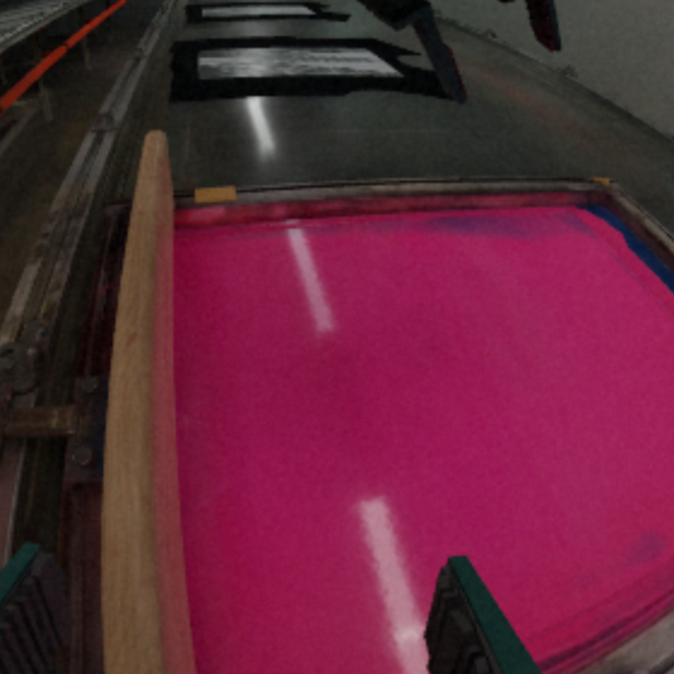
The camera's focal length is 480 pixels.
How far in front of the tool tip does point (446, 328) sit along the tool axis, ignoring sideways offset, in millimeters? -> 325 millimeters
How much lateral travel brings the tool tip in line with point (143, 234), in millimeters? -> Left 82 millimeters
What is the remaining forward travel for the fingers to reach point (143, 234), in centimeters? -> 23.0 centimeters
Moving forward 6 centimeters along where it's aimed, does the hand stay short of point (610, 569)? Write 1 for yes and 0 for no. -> 1
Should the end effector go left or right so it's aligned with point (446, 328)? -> Right
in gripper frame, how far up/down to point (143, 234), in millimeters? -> Up 73 millimeters
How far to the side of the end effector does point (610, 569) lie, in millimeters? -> Right 231 millimeters
